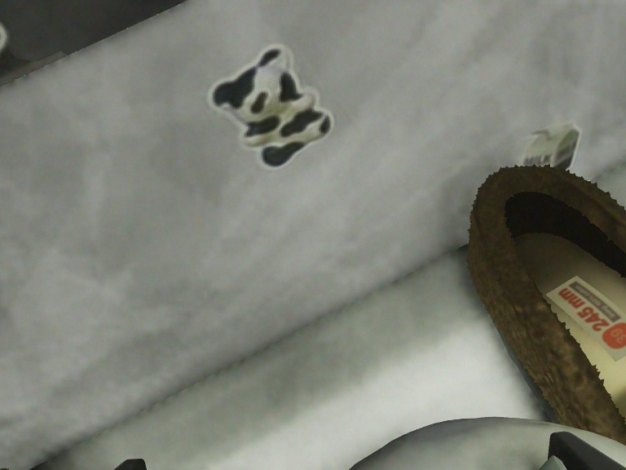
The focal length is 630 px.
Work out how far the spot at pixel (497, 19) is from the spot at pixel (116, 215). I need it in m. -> Approximately 0.177 m.
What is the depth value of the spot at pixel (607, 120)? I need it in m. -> Approximately 0.333 m.
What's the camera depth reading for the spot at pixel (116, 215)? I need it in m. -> 0.255 m or so.
